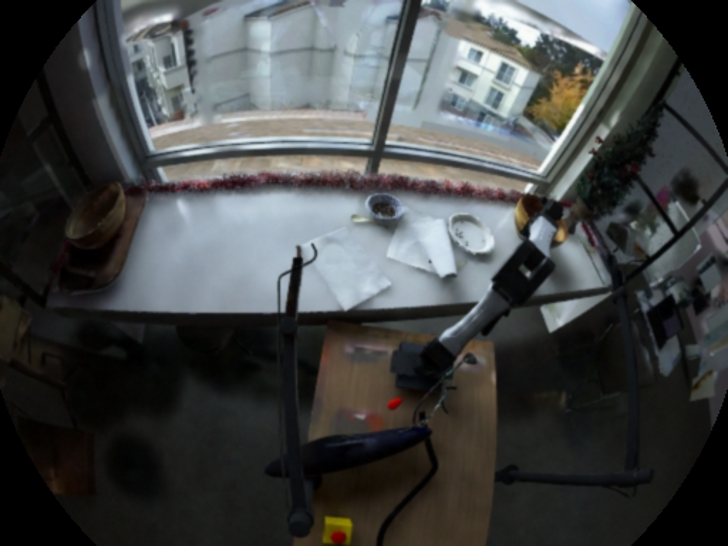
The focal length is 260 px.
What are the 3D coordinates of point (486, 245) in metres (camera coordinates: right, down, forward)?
(0.516, -0.116, 1.019)

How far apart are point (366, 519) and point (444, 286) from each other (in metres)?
0.784

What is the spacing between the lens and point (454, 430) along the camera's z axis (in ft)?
2.210

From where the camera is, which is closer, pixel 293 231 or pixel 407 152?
pixel 293 231

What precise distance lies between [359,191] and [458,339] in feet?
2.400

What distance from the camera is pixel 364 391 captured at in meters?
0.707

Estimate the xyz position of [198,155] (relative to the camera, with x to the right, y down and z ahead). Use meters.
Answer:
(-0.792, -0.561, 0.997)

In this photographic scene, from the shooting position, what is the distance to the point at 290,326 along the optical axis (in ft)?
1.435

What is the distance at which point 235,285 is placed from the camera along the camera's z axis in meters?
0.754

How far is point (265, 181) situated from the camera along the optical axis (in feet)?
3.201

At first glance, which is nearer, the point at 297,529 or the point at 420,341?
the point at 297,529

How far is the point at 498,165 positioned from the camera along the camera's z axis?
1331 millimetres

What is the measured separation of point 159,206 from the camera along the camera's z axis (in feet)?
2.837

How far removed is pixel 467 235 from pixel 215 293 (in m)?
0.967

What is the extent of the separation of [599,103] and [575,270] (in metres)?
1.026

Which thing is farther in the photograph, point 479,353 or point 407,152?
point 407,152

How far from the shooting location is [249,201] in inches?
37.22
